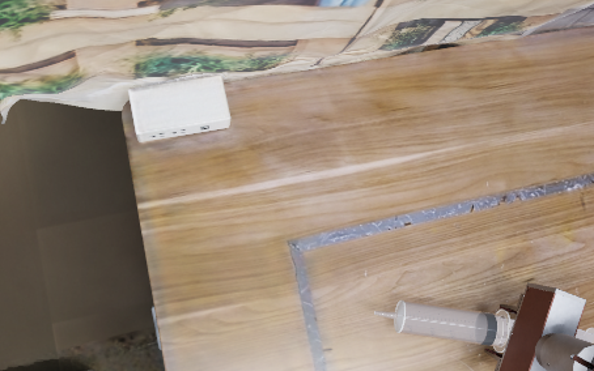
depth to the white box seen at x=187, y=99 (cm) = 98.2
nearest to cam (point x=158, y=46|point x=548, y=41) = point x=158, y=46
point x=520, y=250 camera depth (cm) = 106.8
estimated depth of the clear syringe seen at x=424, y=312 (cm) = 94.9
